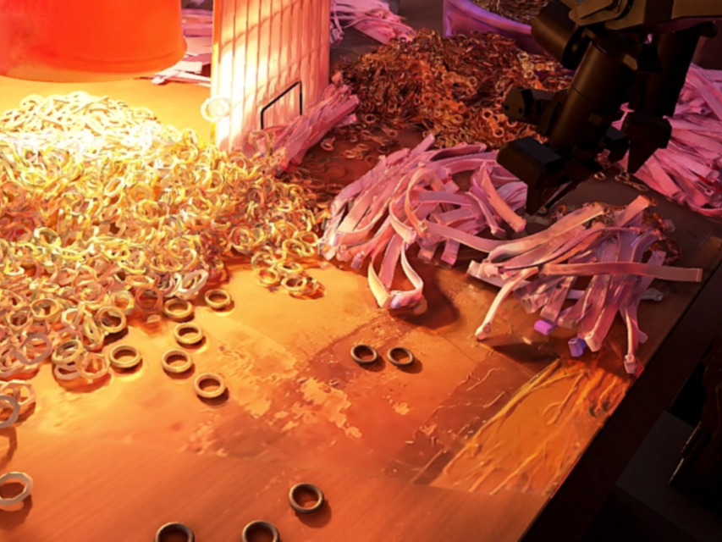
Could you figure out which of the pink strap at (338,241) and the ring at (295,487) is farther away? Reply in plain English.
Between the pink strap at (338,241) and the ring at (295,487), the more distant from the lens is the pink strap.
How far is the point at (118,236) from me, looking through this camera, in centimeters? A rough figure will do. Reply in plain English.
In camera coordinates, the point at (118,236) has a depth of 78 cm.
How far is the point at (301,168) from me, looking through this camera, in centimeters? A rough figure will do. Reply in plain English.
The z-distance from the camera to the point at (301,168) is 101 cm.
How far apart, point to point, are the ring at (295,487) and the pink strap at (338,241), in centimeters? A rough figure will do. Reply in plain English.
The segment joining the ring at (295,487) and the pink strap at (338,241) has a length of 34 cm.
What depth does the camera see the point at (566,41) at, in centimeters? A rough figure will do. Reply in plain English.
The estimated depth of the point at (566,41) from the camera is 72 cm.
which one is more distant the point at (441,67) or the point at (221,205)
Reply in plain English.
Between the point at (221,205) and the point at (441,67), the one that lies farther from the camera is the point at (441,67).
